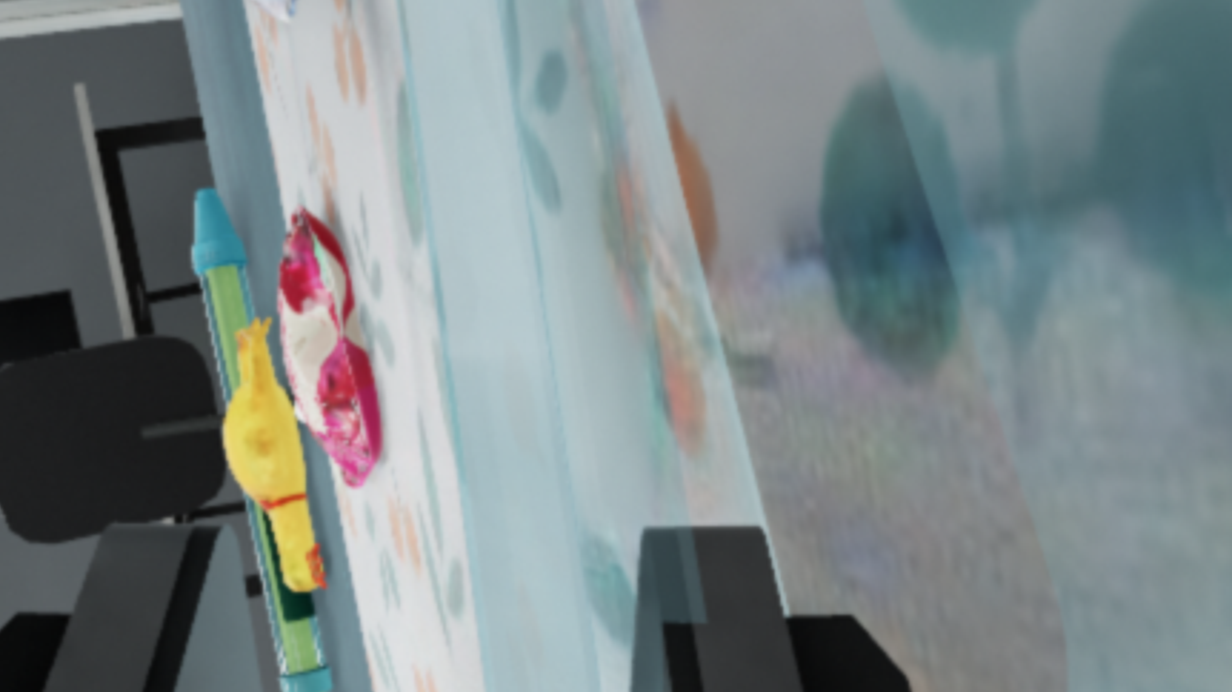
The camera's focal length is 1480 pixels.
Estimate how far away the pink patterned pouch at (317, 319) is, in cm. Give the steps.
Actual span ~ 10.9 cm
Endpoints: (292, 211), (357, 488)
Apparent span = sqrt((357 - 292)**2 + (488 - 211)**2) = 285 px
Distance = focal length * actual span / apparent span = 1480 * 10.9 / 285 = 56.6 cm
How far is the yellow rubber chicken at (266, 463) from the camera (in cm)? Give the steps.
Actual span ~ 14.5 cm
Endpoints: (240, 332), (291, 588)
Apparent span = sqrt((291 - 240)**2 + (588 - 332)**2) = 261 px
Distance = focal length * actual span / apparent span = 1480 * 14.5 / 261 = 82.2 cm
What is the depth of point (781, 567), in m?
0.207
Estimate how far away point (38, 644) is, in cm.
8.3
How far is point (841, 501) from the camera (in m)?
0.185
